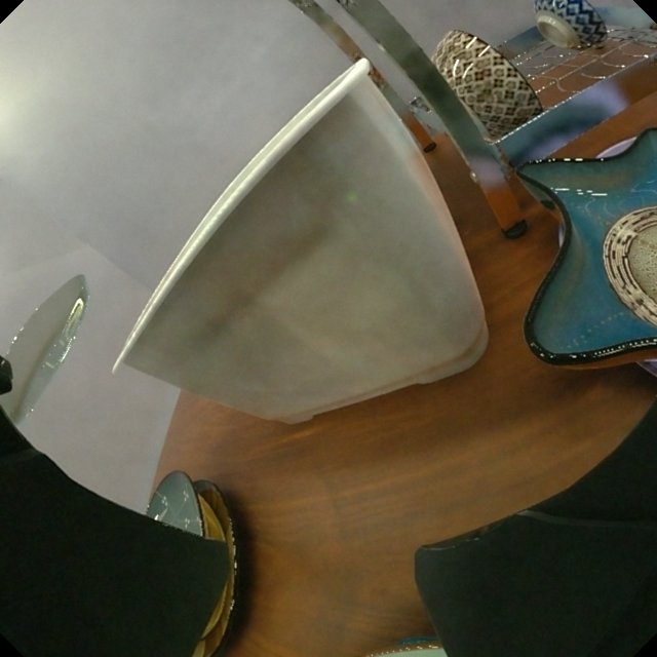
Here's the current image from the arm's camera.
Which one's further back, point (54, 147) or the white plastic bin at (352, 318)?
point (54, 147)

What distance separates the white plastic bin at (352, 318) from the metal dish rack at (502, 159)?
about 15.5cm

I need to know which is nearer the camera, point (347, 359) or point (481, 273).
point (347, 359)

